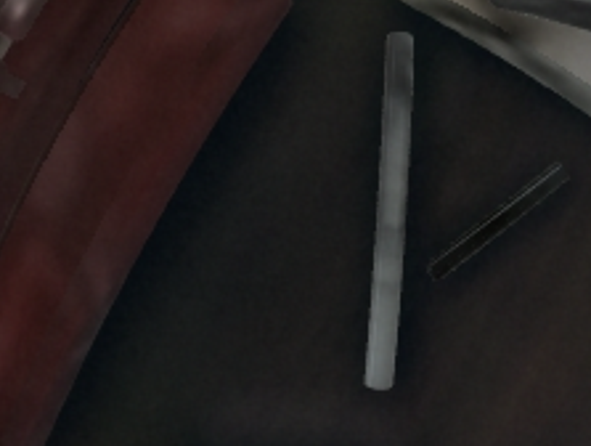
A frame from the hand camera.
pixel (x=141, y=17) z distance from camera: 11.0 cm
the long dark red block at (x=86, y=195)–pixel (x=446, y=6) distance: 9.1 cm
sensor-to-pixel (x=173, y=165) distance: 11.8 cm
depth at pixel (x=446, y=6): 11.5 cm
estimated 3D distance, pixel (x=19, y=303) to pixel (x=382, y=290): 8.3 cm
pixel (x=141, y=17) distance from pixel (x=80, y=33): 2.5 cm
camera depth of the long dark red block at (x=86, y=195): 11.0 cm
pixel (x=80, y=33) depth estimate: 12.4 cm
